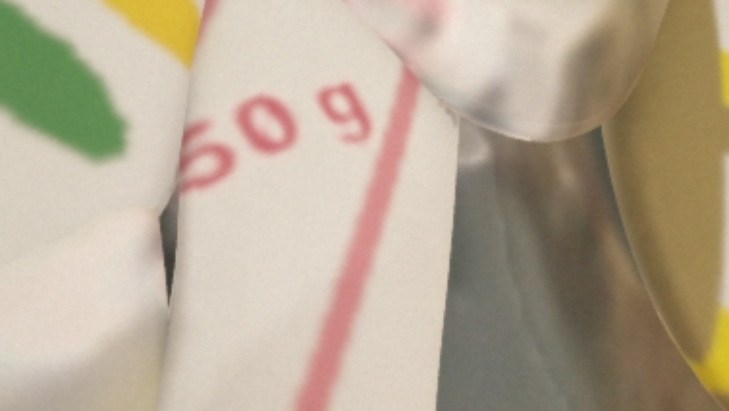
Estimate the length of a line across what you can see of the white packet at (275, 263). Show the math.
Real size ≈ 6.6 cm
Edges: (177, 247), (445, 291)
Size in pixels = sqrt((445 - 177)^2 + (291 - 247)^2) = 272 px
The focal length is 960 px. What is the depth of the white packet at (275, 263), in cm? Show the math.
Depth = focal length * real size / size in pixels = 960 * 6.6 / 272 = 23.3 cm
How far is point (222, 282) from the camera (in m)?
0.203
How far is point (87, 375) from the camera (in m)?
0.184
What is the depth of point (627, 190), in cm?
28.7
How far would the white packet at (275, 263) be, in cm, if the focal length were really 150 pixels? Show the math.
Depth = focal length * real size / size in pixels = 150 * 6.6 / 272 = 3.6 cm
